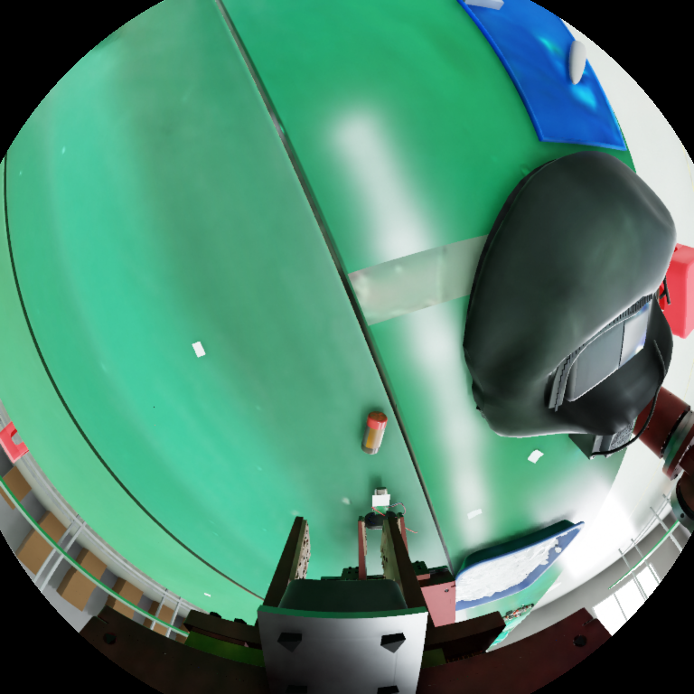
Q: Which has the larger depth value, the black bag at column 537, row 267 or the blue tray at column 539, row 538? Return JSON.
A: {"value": "blue tray"}
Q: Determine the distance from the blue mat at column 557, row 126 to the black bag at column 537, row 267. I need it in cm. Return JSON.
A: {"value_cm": 15.0}
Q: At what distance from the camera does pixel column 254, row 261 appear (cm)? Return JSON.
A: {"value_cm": 17.5}
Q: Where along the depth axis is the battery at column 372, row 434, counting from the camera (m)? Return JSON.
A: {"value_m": 0.204}
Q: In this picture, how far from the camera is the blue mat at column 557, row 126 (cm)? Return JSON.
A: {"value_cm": 12.0}
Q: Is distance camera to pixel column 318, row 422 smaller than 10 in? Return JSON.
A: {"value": true}
